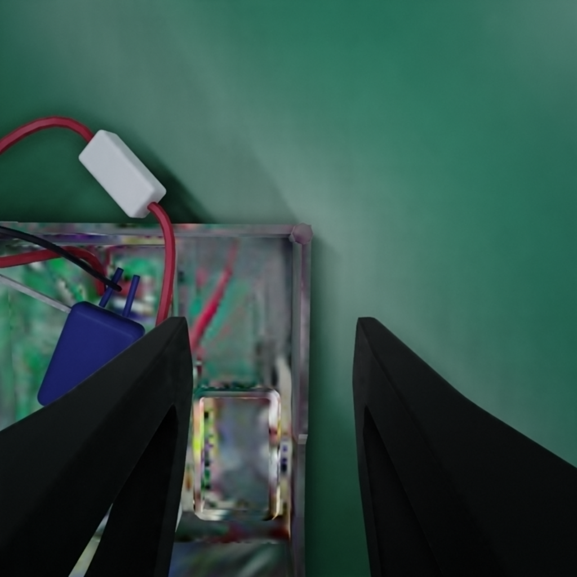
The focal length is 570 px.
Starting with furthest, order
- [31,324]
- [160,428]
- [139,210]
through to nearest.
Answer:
1. [31,324]
2. [139,210]
3. [160,428]

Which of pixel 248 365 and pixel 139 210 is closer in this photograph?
pixel 139 210

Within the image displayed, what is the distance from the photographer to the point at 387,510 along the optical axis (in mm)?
79

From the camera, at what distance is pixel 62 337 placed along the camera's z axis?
0.132m

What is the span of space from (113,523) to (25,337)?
7.5 cm

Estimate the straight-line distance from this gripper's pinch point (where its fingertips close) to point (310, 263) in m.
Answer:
0.033

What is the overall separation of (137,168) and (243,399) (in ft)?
0.220

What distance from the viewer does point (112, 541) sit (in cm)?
7.7

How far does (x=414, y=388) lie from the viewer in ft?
0.210

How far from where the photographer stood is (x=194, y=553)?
0.154 metres

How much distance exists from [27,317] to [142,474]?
2.87 inches

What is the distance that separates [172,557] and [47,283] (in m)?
0.079

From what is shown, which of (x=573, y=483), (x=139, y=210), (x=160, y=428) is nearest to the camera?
(x=573, y=483)

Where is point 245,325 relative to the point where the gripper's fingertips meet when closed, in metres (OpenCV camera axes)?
(-0.008, 0.000, 0.051)

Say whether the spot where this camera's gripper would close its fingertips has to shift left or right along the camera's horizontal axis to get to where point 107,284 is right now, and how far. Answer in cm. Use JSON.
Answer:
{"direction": "left", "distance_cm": 3.8}

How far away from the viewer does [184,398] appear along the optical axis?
0.302 feet

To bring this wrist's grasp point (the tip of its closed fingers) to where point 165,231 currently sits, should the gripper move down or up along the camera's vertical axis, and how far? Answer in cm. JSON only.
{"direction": "up", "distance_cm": 2.2}

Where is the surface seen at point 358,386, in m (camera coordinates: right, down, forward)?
(0.011, 0.016, 0.092)

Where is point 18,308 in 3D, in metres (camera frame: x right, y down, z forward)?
(-0.065, 0.005, 0.138)

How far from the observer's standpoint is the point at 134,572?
0.075m

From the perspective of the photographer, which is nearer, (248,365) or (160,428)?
(160,428)

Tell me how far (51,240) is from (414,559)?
0.375 ft

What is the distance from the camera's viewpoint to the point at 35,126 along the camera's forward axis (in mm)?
121

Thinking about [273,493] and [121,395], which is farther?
[273,493]

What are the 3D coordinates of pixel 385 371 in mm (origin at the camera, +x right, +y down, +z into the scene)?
(12, 10, 69)

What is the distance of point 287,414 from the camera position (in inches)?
5.99
